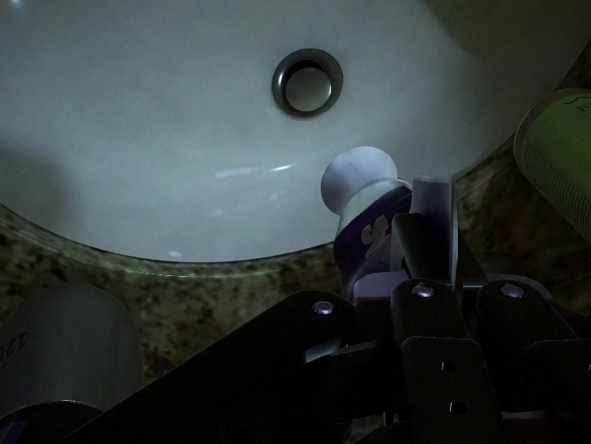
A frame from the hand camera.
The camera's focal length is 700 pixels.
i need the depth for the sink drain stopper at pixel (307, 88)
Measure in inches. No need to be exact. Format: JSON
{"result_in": 22}
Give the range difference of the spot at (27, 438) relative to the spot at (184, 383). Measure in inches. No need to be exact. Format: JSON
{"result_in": 12}
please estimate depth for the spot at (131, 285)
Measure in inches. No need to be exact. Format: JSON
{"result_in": 18}
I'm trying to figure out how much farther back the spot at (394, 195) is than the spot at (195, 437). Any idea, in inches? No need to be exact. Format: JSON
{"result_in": 6}
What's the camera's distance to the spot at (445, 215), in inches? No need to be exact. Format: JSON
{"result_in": 6}
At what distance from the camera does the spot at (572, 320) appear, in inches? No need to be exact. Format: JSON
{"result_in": 5}
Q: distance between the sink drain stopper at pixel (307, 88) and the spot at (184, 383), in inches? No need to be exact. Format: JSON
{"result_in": 19}
